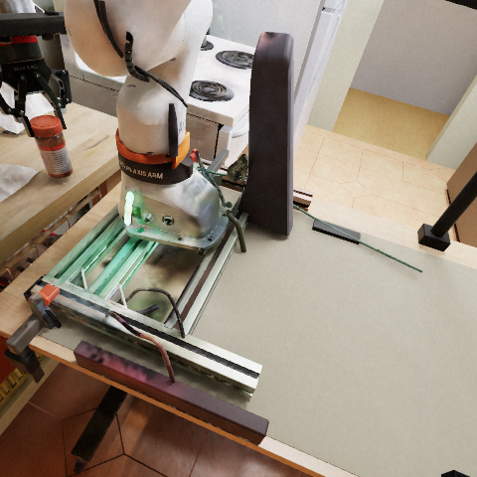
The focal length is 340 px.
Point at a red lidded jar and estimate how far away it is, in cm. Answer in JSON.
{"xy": [60, 166], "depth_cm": 68.2}
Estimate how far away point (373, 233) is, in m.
0.810
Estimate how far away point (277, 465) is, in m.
1.197
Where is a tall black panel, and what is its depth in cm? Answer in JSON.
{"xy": [271, 186], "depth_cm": 68.0}
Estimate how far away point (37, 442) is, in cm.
114.1
